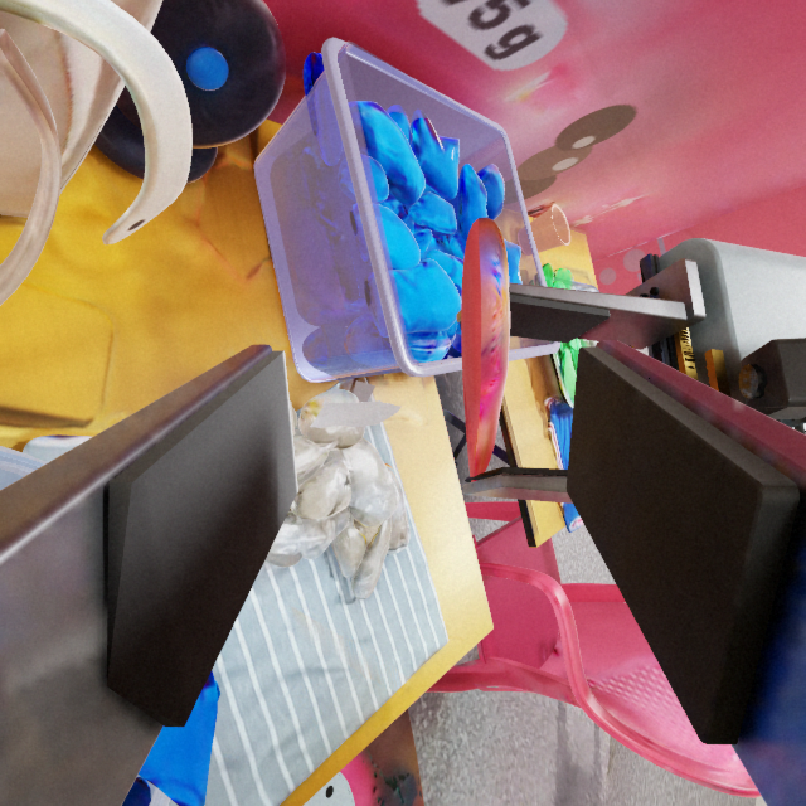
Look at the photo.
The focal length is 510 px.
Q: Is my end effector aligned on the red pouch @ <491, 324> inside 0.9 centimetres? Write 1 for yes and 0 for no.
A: 0
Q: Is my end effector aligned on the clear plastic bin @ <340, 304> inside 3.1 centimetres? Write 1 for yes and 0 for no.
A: 0
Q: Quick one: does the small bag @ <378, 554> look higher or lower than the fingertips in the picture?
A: lower
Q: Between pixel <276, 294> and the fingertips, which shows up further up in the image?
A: pixel <276, 294>
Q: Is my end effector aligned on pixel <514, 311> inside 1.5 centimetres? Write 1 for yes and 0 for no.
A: 0
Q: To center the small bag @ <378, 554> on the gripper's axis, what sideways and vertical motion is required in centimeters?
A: 4.1 centimetres to the left, 25.2 centimetres down
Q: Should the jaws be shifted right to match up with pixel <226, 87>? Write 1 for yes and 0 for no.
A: 0
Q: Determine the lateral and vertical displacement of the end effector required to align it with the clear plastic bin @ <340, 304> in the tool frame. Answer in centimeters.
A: 7.0 centimetres to the left, 2.4 centimetres down
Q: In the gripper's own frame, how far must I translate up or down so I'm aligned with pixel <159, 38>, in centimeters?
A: 14.8 centimetres up
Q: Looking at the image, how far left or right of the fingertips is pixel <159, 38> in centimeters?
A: 17.2 centimetres to the left
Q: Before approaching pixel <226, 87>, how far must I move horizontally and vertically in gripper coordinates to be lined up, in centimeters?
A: 14.8 centimetres to the left, 13.1 centimetres up
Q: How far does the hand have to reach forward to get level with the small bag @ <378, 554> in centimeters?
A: 31.5 centimetres
